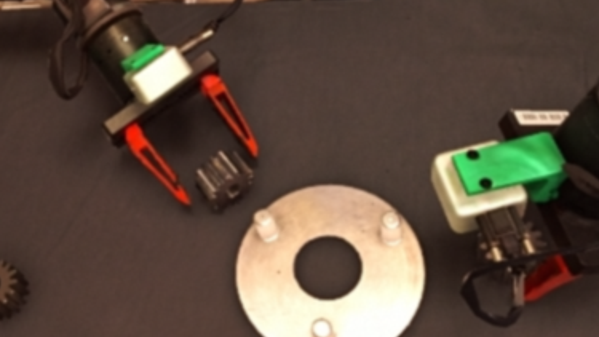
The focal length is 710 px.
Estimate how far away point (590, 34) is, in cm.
59.5
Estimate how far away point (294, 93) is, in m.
0.632
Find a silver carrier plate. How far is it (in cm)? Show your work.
Position in the image: (372, 326)
Edges: (236, 275), (424, 275)
Size in pixels = 424 - 236 = 188 px
Real size: about 13.6 cm
Distance = focal length * real size / size in pixels = 710 * 13.6 / 188 = 51.4 cm
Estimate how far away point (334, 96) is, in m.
0.620
